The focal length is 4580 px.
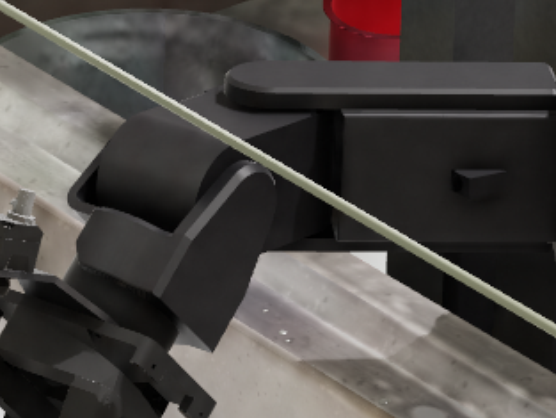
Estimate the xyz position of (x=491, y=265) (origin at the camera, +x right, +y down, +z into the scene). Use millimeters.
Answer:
(125, 33, 2686)

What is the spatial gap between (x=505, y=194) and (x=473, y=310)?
638 millimetres

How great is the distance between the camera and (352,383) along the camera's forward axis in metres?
2.117

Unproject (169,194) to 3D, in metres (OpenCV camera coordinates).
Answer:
(-0.047, -0.006, 2.000)

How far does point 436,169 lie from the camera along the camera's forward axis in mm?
2051

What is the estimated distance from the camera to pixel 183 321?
1.991 meters

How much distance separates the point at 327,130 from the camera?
205.4cm

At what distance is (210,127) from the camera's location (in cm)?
136.1

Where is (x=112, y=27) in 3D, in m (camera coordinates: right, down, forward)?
(-0.124, -0.136, 3.440)

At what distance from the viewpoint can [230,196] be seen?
6.543 feet

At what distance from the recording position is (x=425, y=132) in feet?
6.708

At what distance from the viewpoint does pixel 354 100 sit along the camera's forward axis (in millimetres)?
2044

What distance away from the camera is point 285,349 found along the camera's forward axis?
2141 millimetres

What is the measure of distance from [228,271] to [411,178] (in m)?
0.101
